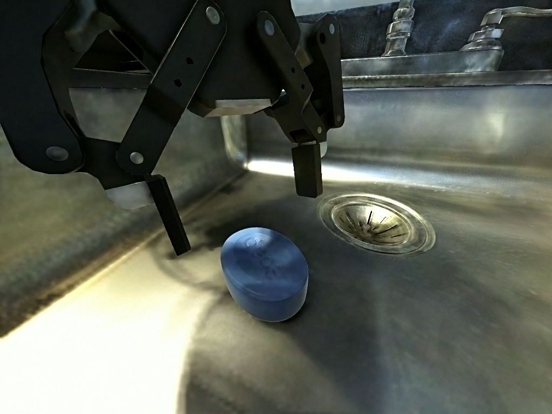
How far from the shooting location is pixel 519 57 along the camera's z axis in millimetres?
278

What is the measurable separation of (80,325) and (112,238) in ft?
0.27

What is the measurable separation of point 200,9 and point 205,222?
0.608ft

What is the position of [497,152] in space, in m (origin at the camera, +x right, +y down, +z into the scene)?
(0.286, -0.070, 0.238)

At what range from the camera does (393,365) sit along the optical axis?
0.10m

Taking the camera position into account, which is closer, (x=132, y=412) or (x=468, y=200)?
(x=132, y=412)

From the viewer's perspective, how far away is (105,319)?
0.12 meters

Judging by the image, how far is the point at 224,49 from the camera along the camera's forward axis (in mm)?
77

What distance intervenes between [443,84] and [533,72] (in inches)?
3.04

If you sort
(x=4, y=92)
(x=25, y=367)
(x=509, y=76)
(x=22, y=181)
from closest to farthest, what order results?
1. (x=4, y=92)
2. (x=25, y=367)
3. (x=22, y=181)
4. (x=509, y=76)

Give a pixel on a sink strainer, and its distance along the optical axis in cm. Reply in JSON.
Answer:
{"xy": [371, 216], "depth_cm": 26.0}

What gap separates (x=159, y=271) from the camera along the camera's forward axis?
0.515ft

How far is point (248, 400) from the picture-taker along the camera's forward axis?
91 millimetres

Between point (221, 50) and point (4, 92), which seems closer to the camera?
point (4, 92)

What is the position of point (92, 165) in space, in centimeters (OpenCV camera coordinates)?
(-6.3, -1.4, 6.3)

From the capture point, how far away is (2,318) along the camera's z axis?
4.78 inches

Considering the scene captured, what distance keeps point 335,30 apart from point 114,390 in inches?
9.00

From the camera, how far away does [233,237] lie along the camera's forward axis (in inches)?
5.83
